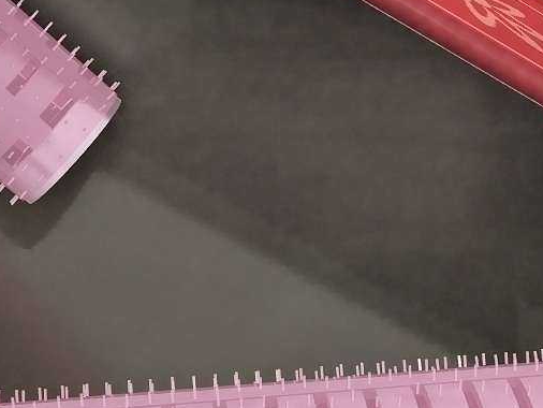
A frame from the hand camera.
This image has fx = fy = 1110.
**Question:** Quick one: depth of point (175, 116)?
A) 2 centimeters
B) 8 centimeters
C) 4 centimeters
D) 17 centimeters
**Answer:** D

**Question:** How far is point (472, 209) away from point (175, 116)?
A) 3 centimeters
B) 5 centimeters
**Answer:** B

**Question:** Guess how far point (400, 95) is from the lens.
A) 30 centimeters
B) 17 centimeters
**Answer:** B

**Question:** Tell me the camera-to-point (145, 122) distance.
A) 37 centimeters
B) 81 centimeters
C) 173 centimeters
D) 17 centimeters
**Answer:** D

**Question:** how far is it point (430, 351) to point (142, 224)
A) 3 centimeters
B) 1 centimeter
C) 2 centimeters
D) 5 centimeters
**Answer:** D

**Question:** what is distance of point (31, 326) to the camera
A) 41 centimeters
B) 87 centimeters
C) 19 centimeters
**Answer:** C

